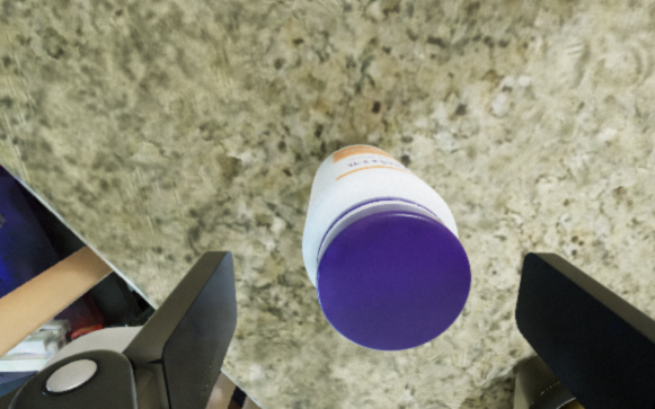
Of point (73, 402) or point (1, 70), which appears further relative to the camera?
point (1, 70)

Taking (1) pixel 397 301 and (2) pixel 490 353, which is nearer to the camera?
(1) pixel 397 301

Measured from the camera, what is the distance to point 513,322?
209 millimetres

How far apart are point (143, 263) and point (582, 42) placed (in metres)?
0.262

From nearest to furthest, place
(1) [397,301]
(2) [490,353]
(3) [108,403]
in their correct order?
(3) [108,403] → (1) [397,301] → (2) [490,353]

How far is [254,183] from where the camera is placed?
0.184 m

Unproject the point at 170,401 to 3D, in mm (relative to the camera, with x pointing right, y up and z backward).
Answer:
(-23, -29, -52)

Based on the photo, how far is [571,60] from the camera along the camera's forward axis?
0.166m

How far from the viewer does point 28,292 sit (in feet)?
0.800

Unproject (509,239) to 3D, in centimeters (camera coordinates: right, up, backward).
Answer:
(10.5, -2.0, -19.3)

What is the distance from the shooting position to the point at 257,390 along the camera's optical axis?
0.223 m

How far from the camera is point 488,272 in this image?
19.9 cm

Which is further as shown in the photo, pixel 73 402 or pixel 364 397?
pixel 364 397

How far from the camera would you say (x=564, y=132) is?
17.6 cm

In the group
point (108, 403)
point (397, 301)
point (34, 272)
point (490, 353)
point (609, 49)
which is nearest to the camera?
point (108, 403)

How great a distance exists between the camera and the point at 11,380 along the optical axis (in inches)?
19.05

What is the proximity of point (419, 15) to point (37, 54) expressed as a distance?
190 mm

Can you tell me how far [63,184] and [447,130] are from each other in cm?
20.9

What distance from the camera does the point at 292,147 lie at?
0.585 ft

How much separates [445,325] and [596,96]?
0.161m

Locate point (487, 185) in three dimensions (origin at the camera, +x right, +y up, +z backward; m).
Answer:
(0.088, 0.011, -0.184)

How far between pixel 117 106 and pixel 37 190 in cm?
6.8

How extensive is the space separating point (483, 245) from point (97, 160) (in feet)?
0.717
